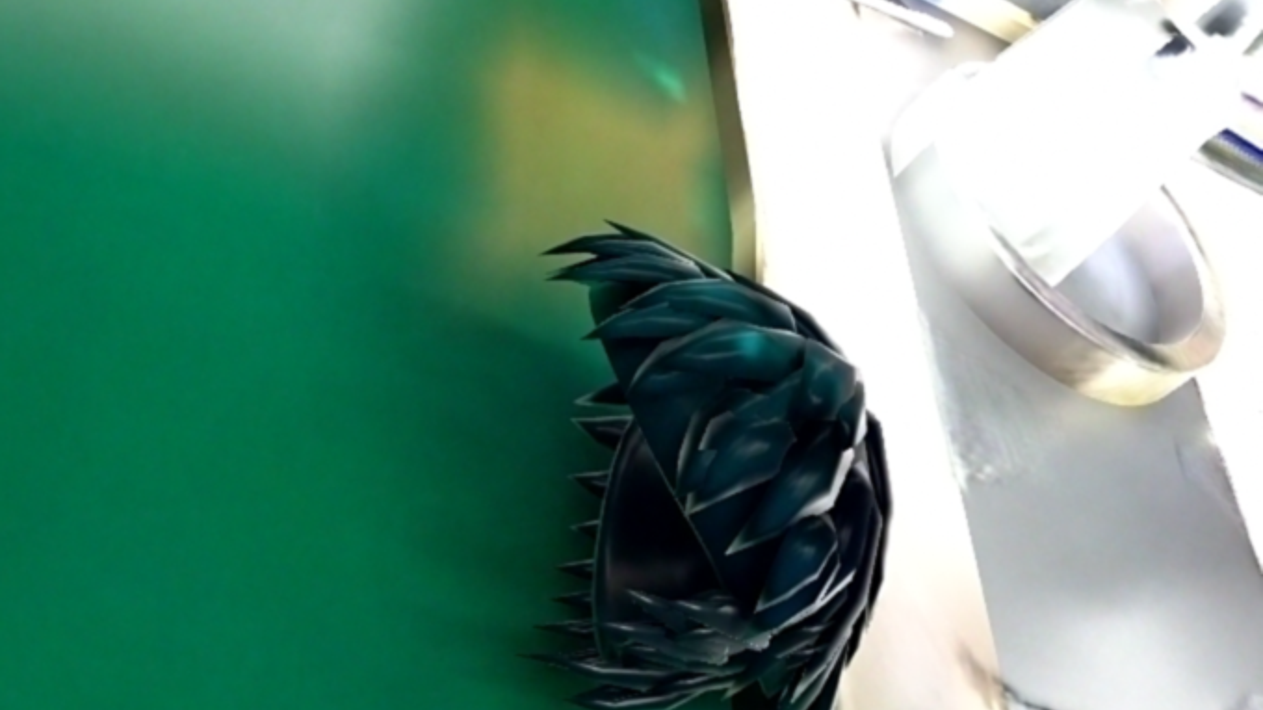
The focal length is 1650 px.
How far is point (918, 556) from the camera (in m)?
0.29
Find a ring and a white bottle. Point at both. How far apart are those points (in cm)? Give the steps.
Ring: at (1003, 307), depth ≈ 33.8 cm
White bottle: at (1026, 114), depth ≈ 33.6 cm
Difference in the image plane ≈ 3.9 cm
Depth difference = 33.8 - 33.6 = 0.2 cm
Distance = √(difference in the image plane² + depth difference²) = √(3.9² + 0.2²) = 3.9 cm
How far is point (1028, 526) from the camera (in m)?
0.31
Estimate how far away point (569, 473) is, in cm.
26.4
